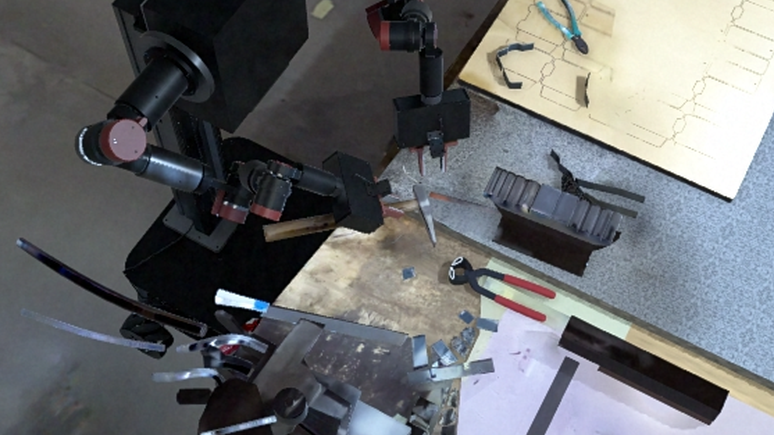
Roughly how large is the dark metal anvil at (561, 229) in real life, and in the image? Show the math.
Real span ~ 22.8 cm
Opposite edges: (493, 202), (605, 247)
Apparent span = sqrt((605 - 493)**2 + (247 - 202)**2) = 121 px
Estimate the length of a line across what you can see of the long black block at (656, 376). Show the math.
Real span ~ 30.2 cm
Opposite edges: (563, 330), (721, 409)
Apparent span = sqrt((721 - 563)**2 + (409 - 330)**2) = 177 px
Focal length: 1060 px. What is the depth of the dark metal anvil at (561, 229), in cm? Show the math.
Depth = focal length * real span / apparent span = 1060 * 22.8 / 121 = 199.7 cm
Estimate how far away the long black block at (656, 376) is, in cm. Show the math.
Depth = focal length * real span / apparent span = 1060 * 30.2 / 177 = 180.9 cm
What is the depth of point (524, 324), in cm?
201.6
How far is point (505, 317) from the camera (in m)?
2.024
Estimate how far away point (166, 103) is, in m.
1.913
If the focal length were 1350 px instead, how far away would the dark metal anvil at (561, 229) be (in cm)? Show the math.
Depth = focal length * real span / apparent span = 1350 * 22.8 / 121 = 254.4 cm
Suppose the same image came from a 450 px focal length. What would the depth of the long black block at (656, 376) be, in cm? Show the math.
Depth = focal length * real span / apparent span = 450 * 30.2 / 177 = 76.8 cm
